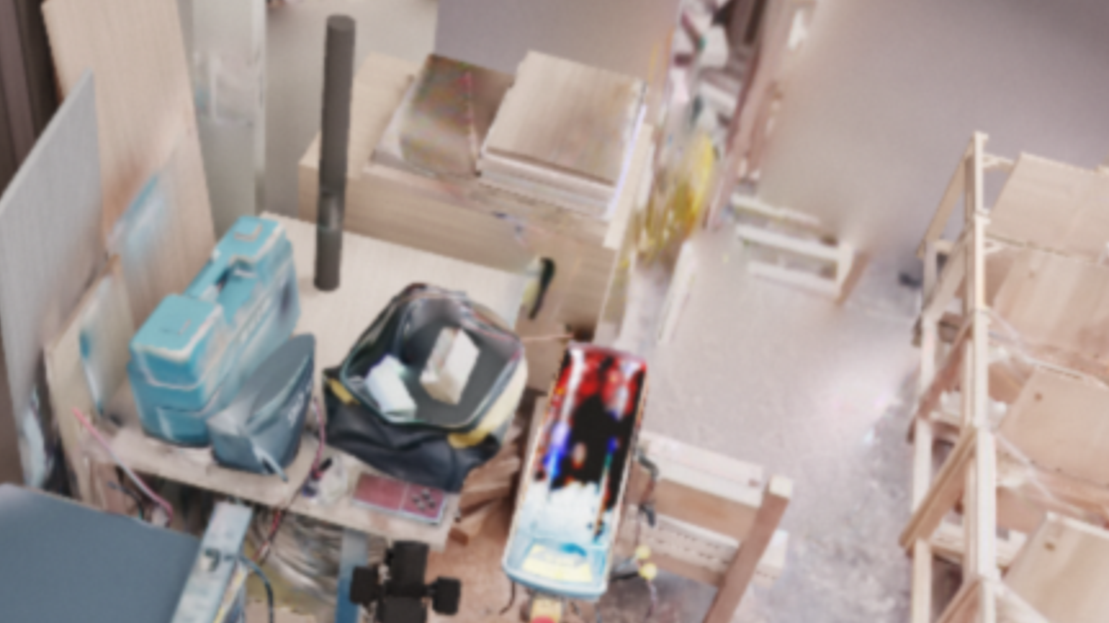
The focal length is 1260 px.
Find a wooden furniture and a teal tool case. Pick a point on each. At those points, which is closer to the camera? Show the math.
Wooden furniture: at (732, 485), depth ≈ 253.4 cm
Teal tool case: at (173, 359), depth ≈ 215.8 cm
Comparison: 215.8 < 253.4
Closer: teal tool case
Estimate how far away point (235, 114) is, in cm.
287.7
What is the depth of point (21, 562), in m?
2.003
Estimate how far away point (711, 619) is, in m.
2.776
